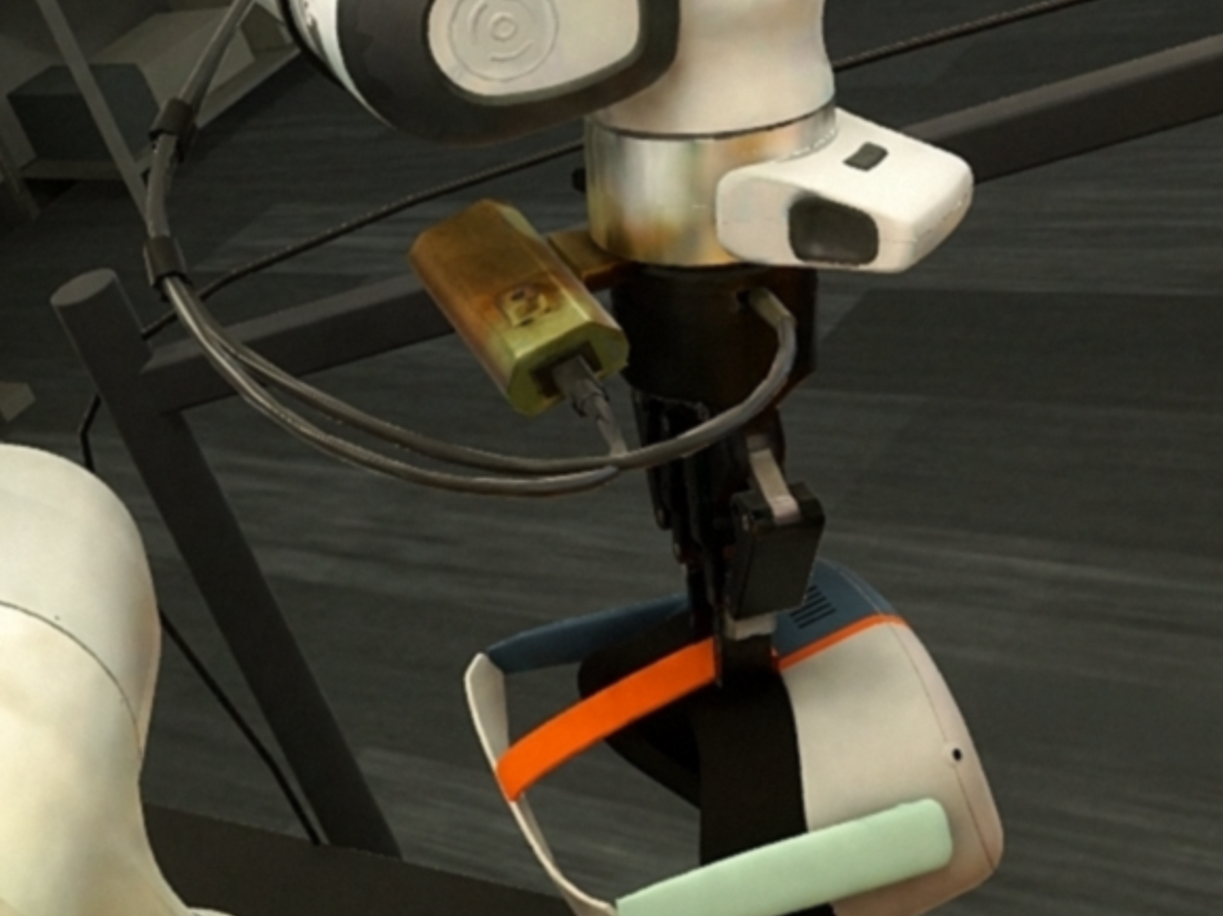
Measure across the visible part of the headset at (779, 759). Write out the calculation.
Real size ≈ 17.7 cm
Opposite edges: (527, 837), (956, 706)
Size in the image = √((956 - 527)² + (837 - 706)²) = 449 px
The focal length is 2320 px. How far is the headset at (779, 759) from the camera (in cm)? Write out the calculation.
Depth = focal length · real size / size in the image = 2320 · 17.7 / 449 = 91.5 cm
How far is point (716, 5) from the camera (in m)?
0.75
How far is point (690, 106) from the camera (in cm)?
77.0
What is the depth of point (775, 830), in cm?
84.2
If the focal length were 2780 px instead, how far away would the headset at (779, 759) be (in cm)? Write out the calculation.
Depth = focal length · real size / size in the image = 2780 · 17.7 / 449 = 109.6 cm
